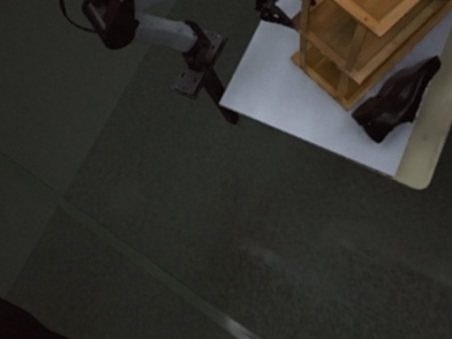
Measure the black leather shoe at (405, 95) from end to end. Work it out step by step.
Actual size ~ 27.0 cm
Edges: (366, 133), (441, 62)
Apparent size = sqrt((441 - 366)**2 + (133 - 62)**2) = 103 px
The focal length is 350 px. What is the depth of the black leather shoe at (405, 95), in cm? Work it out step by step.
Depth = focal length * actual size / apparent size = 350 * 27.0 / 103 = 91.7 cm
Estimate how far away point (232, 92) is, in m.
1.01
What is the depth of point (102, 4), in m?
0.67
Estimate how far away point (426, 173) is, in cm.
92.6
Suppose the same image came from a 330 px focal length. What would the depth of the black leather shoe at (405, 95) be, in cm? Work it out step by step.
Depth = focal length * actual size / apparent size = 330 * 27.0 / 103 = 86.5 cm
